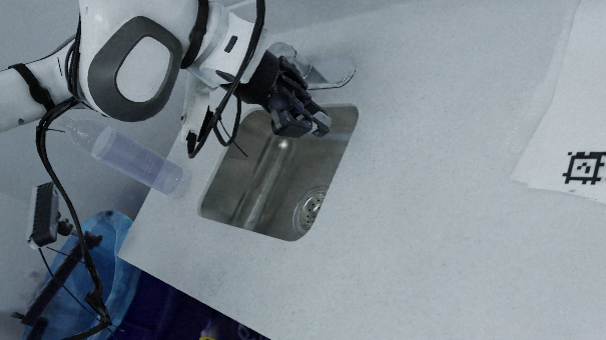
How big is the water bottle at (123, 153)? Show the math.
Physical span: about 28.4 cm
Endpoints: (60, 120), (187, 186)
Span in the image = sqrt((187 - 60)^2 + (186 - 120)^2) = 143 px
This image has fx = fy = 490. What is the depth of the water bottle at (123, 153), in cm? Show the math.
Depth = focal length * physical span / span in the image = 490 * 28.4 / 143 = 97.3 cm
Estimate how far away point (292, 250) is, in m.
0.792
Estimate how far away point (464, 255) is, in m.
0.585
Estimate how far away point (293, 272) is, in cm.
76.9
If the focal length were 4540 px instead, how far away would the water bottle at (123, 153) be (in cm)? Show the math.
Depth = focal length * physical span / span in the image = 4540 * 28.4 / 143 = 901.7 cm
